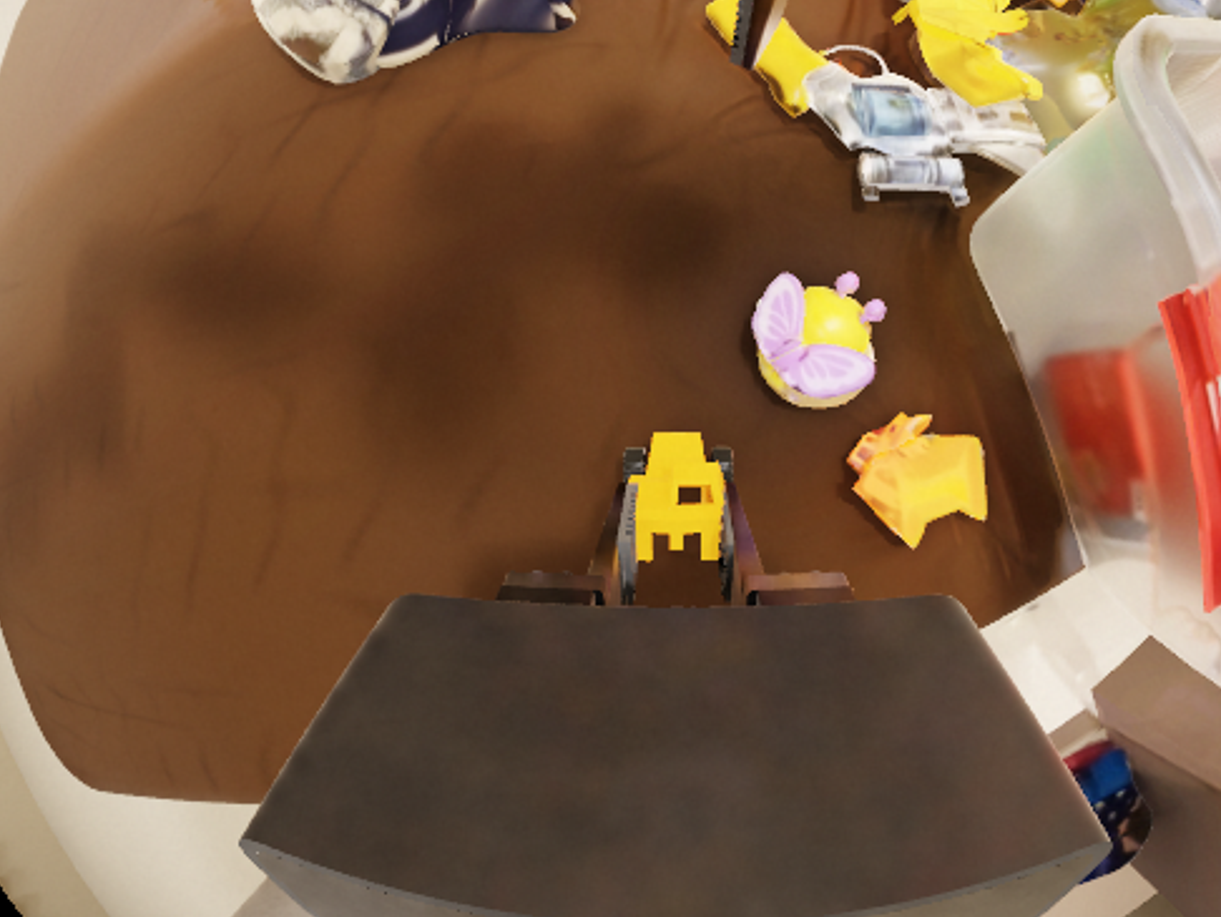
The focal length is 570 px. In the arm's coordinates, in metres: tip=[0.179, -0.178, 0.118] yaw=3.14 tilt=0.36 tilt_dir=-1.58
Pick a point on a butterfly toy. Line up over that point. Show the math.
Butterfly toy: pixel (822, 330)
Spot straight below the gripper: (676, 487)
Offset right in the image ~ 0.064 m
Offset up in the image ~ 0.072 m
Image right, in the arm's axes = (cos(yaw), sin(yaw)) = (cos(3.14), sin(3.14)) = (-1.000, 0.002)
Image up, in the arm's axes = (-sin(yaw), cos(yaw)) = (-0.002, -1.000)
Move = offset right * image right + offset up * image up = 0.064 * (-1.000, 0.002) + 0.072 * (-0.002, -1.000) = (-0.064, -0.072) m
New position = tip + move = (0.179, -0.178) + (-0.064, -0.072) = (0.115, -0.250) m
Length of the move = sqrt((-0.064)**2 + (-0.072)**2) = 0.096 m
Lined up before moving (within 0.02 m)? 0.096 >= 0.02, so no
